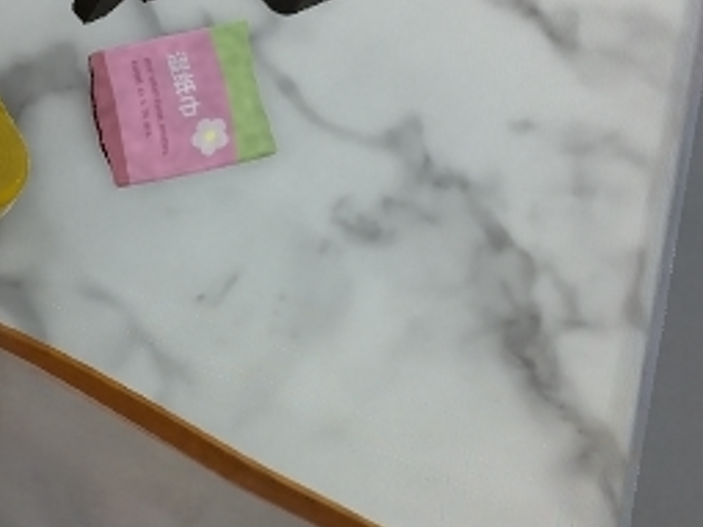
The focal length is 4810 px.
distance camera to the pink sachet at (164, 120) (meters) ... 1.73
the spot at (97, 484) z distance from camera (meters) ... 1.57
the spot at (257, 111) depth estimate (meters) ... 1.75
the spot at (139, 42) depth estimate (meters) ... 1.74
